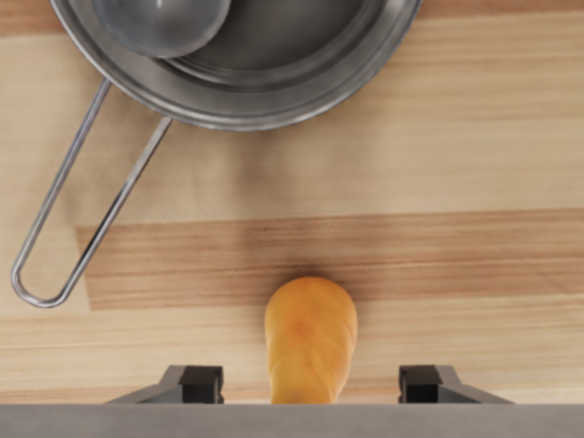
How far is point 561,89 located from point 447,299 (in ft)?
0.250

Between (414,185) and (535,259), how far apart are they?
0.158 feet

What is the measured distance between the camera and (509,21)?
20.5cm

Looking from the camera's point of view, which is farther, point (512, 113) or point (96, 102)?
point (512, 113)

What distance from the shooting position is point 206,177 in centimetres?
22.6

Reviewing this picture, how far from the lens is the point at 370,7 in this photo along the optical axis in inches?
7.99

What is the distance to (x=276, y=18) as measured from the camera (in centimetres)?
20.6

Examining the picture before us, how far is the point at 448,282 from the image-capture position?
9.33 inches

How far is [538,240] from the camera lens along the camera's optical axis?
230mm

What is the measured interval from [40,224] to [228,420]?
94 millimetres

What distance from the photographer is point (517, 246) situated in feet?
0.759

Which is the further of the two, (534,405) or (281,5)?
(281,5)

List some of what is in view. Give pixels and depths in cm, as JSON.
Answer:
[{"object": "silver metal pan", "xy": [308, 72], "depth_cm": 21.0}]

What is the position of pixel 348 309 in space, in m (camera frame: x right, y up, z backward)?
(0.018, -0.029, -0.230)

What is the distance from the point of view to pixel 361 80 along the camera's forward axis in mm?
185

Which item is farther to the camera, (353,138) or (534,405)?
(353,138)

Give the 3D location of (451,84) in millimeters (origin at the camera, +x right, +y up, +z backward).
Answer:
(47, 40, -213)

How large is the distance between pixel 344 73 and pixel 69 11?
71mm
